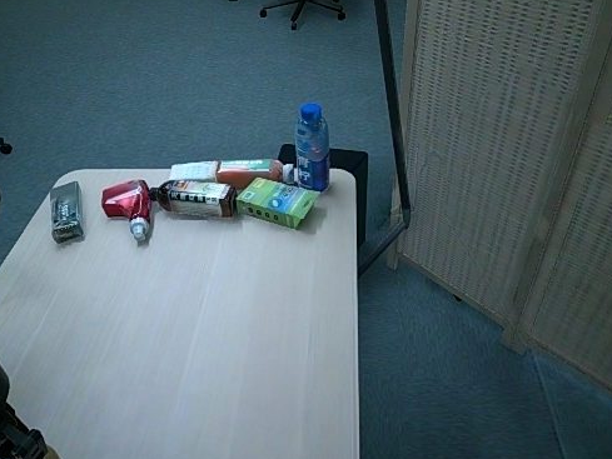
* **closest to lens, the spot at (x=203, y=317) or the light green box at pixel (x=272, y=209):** The spot at (x=203, y=317).
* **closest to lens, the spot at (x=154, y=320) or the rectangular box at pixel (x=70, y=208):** The spot at (x=154, y=320).
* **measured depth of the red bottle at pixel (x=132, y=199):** 111.5 centimeters.
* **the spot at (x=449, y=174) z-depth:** 154.8 centimeters.
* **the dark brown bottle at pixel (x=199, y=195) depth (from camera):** 107.9 centimeters.
